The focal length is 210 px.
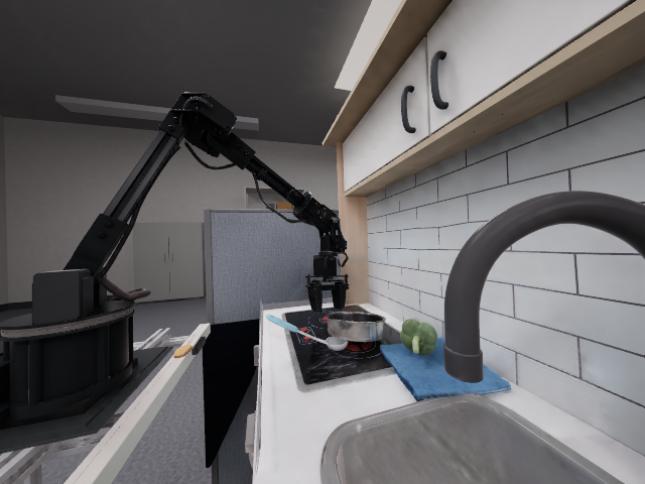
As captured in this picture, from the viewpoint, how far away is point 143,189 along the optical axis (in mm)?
271

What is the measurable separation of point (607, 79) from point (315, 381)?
1.231 ft

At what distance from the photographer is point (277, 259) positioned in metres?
0.63

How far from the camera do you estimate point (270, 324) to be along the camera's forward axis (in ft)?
1.45

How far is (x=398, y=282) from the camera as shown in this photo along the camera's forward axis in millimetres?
440

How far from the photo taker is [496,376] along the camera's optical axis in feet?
0.79

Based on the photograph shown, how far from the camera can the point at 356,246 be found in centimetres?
55.7

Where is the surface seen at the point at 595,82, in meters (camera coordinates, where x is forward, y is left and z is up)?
(0.166, -0.213, 0.125)

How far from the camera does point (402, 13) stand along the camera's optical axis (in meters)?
0.24

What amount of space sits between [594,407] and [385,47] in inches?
17.26

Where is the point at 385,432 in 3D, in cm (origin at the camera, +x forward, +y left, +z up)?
(18.6, -5.5, -16.6)

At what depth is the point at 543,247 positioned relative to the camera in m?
0.21

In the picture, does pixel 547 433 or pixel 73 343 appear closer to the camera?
pixel 547 433

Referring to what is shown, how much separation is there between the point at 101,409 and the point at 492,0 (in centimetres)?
52.9

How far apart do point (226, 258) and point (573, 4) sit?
0.66 meters

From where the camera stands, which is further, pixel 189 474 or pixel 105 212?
pixel 189 474

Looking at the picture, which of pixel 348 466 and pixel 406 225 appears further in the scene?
pixel 406 225
